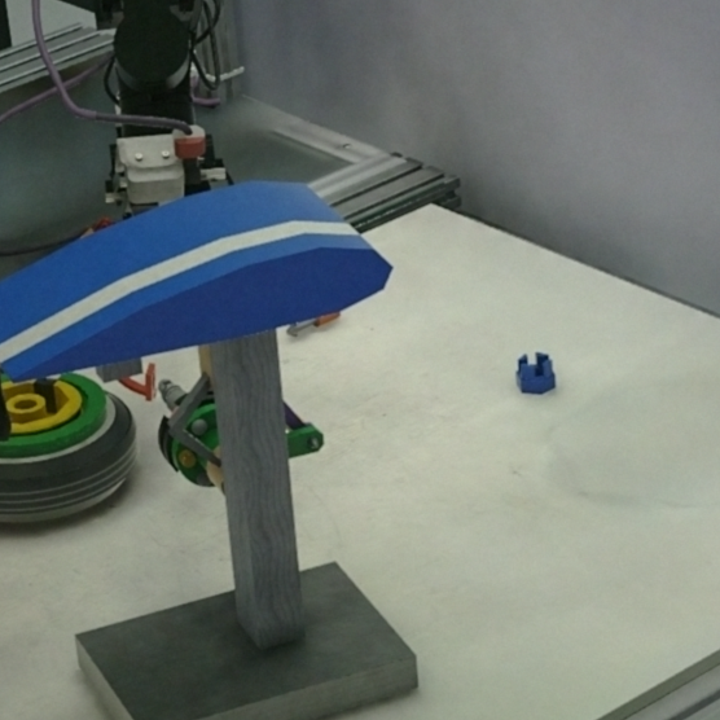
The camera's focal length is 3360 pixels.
Camera-to-tyre @ (31, 484) range? Round it. Don't use digits.
Answer:
two hundred fifty-three centimetres
In three-dimensional space, how far apart are the tyre @ (31, 484) and pixel (543, 83)? Round it. Don't use digits.
Answer:
sixty-seven centimetres
How much distance separates the camera from the nut @ (534, 385)? Round it. Don't use digits.
Answer:
two hundred sixty-eight centimetres
What is the distance between the nut @ (534, 385) and pixel (532, 692), measured point to point? Round it. Don't use digits.
Answer:
forty-three centimetres
Give the depth of pixel (532, 692) relative to the camera. Round it. Don't use digits.
Answer:
two hundred thirty centimetres
Determine whether pixel (653, 461) is located at a distance greater than 400 centimetres from the camera. True or false?
Answer:
false
Is pixel (161, 149) nearer to the point the photo was taken from than pixel (69, 314)? True or false?
Answer:
false
